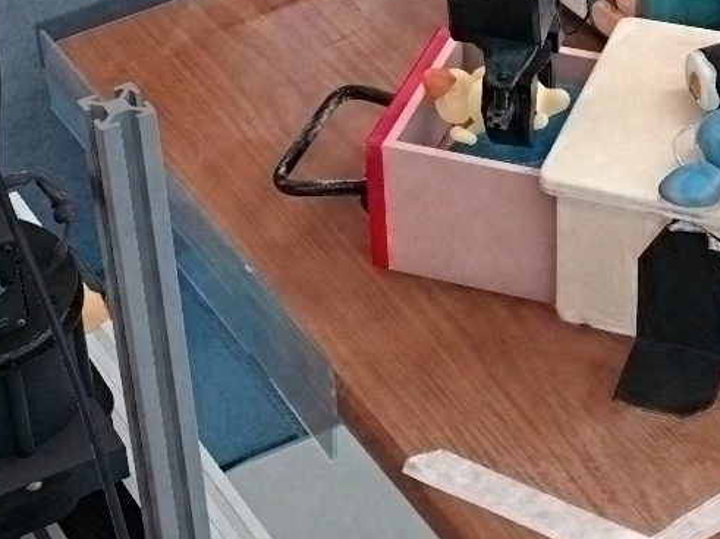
measured distance the yellow plush toy at pixel (453, 85) to the spot at pixel (716, 365) (cm) ... 20
the spot at pixel (578, 495) camera range (cm) ... 110
the yellow plush toy at pixel (453, 85) z-depth (cm) ... 120
point-to-point distance the spot at pixel (159, 103)–the spot at pixel (390, 154) (cm) ... 23
the spot at pixel (159, 103) distance from viewpoint (cm) ... 136
the spot at pixel (59, 494) to the spot at pixel (578, 495) dist (cm) ... 24
the spot at pixel (716, 365) observed depth (cm) ... 116
direct distance the spot at pixel (44, 274)–the spot at pixel (601, 503) (cm) ... 28
